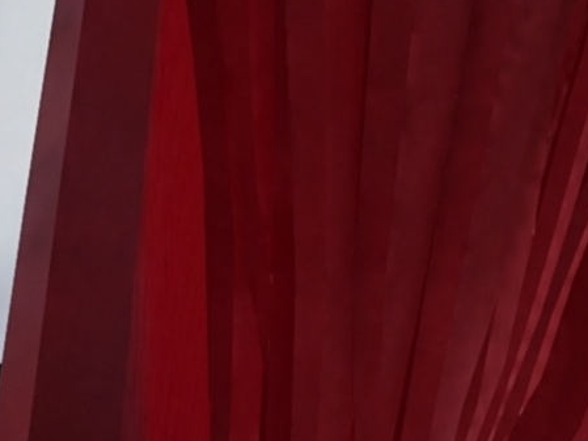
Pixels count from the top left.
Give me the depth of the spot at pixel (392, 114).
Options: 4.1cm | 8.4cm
8.4cm
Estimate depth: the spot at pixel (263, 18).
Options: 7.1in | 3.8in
3.8in
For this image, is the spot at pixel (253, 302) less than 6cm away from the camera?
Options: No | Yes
No
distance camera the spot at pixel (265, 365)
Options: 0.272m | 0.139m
0.139m
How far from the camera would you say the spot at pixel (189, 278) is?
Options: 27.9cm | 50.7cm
27.9cm
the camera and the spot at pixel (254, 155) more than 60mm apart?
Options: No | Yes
Yes
